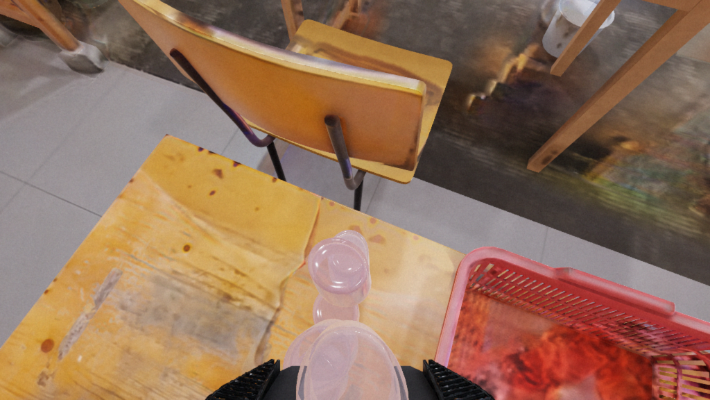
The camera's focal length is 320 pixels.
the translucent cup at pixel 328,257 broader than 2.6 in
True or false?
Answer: False.
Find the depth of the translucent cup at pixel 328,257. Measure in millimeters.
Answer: Approximately 274 mm.
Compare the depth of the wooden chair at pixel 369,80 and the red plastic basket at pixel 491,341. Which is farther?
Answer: The red plastic basket.
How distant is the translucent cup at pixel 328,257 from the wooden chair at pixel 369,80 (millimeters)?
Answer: Approximately 181 mm.
